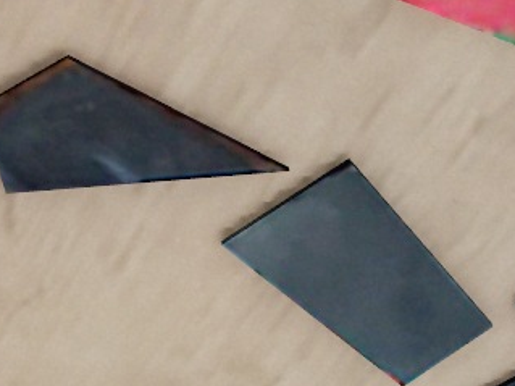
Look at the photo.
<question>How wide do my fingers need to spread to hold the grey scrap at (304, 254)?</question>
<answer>Approximately 3.2cm.</answer>
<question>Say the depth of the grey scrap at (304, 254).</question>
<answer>Its depth is about 24.4cm.</answer>
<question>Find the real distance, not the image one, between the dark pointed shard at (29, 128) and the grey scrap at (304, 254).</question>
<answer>I get 6.9cm.</answer>
